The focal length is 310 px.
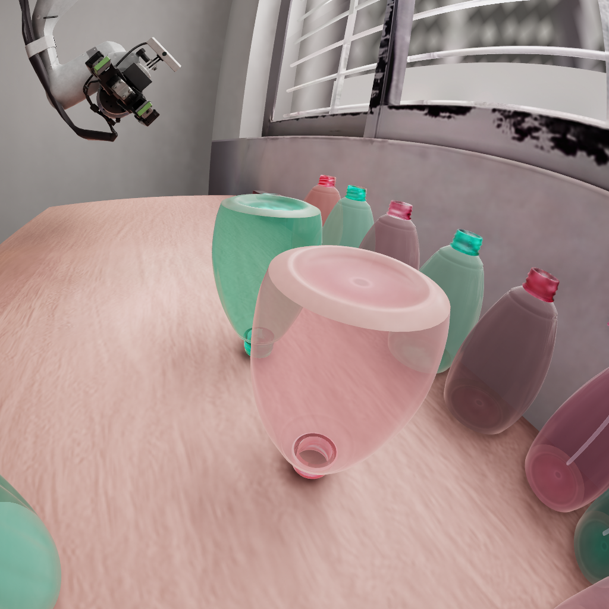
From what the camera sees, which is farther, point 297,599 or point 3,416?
point 3,416

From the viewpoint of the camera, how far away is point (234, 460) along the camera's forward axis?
17.7 centimetres

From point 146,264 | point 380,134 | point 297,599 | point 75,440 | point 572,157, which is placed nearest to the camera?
point 297,599

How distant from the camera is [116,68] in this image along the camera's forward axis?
0.29 meters

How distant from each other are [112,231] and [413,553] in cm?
65.1

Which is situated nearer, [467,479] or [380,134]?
[467,479]

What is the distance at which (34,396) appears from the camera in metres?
0.17

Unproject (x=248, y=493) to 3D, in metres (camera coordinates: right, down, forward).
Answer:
(-0.033, 0.112, 0.158)

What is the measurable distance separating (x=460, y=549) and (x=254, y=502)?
5.15 inches

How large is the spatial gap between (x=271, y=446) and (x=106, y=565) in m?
0.13

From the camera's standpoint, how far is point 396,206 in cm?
31.0

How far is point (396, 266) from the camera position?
133 mm

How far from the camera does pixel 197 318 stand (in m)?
0.31

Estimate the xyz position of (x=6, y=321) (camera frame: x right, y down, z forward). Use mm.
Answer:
(-342, 19, 236)

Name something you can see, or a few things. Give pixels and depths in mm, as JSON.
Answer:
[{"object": "empty bottle", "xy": [516, 376], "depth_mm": 179}]

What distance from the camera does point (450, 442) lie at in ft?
0.68

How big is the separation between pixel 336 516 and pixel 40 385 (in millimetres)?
248

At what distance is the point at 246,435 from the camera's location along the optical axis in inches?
7.70
